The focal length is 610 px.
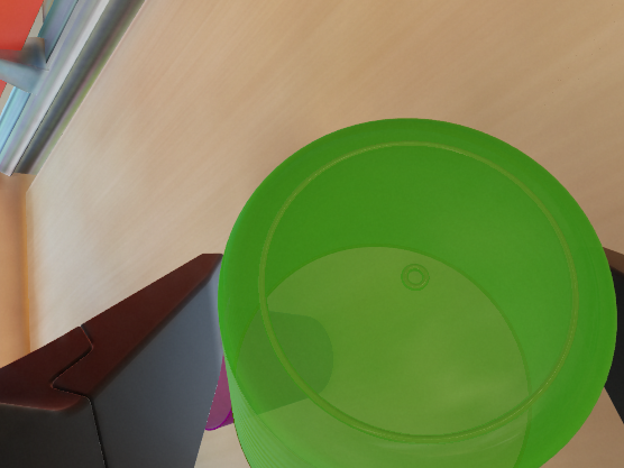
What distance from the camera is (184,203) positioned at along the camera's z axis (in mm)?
585

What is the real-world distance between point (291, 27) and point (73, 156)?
504mm

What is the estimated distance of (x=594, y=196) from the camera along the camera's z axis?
0.277 metres

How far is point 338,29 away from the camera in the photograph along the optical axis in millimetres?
421

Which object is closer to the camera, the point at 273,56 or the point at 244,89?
the point at 273,56

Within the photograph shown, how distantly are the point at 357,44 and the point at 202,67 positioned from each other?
0.215 m

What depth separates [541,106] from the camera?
29.9cm

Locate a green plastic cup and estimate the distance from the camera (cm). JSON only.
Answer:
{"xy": [401, 318], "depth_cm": 8.0}

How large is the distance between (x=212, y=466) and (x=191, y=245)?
0.636 ft

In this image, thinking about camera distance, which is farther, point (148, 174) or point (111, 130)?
point (111, 130)

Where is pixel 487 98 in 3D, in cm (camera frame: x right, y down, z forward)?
(9.2, -7.1, 32.4)

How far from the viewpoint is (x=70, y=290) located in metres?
0.832

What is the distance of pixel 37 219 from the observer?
3.202ft

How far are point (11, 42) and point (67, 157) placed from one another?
0.168 meters

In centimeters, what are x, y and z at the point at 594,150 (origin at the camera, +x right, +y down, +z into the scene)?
(12.7, -3.7, 27.8)

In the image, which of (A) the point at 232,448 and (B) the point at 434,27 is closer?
(B) the point at 434,27

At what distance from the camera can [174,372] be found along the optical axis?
81 mm

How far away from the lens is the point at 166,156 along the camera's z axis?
62.1 centimetres
